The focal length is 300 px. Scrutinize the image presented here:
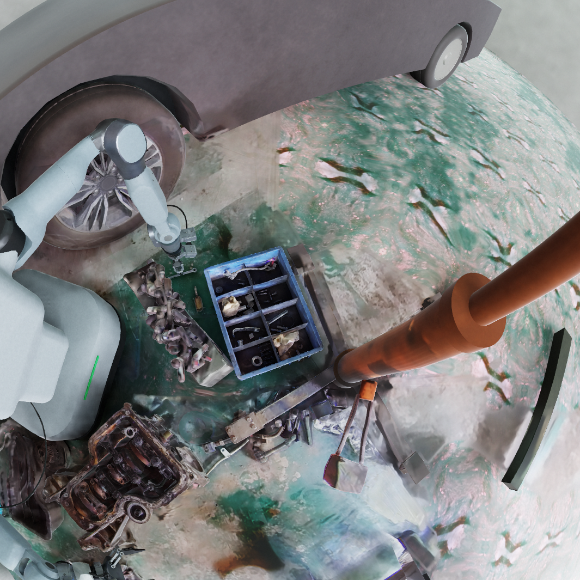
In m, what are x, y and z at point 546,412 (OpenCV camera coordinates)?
(1.318, 0.624, 1.049)

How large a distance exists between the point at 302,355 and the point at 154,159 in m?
0.937

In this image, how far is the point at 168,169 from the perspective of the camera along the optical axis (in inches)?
42.85

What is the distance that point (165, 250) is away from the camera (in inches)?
37.53

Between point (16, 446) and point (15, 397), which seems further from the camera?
point (16, 446)

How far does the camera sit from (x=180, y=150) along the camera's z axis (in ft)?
3.443

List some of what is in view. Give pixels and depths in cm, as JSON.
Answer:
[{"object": "dirty engine block", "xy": [160, 462], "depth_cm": 67.2}, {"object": "grey metal crane leg", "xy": [270, 411], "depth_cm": 94.8}]

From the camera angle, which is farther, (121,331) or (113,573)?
(121,331)

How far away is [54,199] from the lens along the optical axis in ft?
1.474

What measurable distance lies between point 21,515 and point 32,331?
1051mm

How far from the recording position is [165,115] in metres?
0.868

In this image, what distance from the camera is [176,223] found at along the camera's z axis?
85.7 cm

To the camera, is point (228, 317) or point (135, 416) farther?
point (228, 317)

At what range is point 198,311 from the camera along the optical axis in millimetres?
1128

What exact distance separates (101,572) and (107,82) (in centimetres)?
145.0

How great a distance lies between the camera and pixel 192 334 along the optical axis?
88.4cm

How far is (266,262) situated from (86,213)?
0.763 metres

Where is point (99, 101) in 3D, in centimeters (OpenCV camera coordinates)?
(-56.8, -57.7, 65.2)
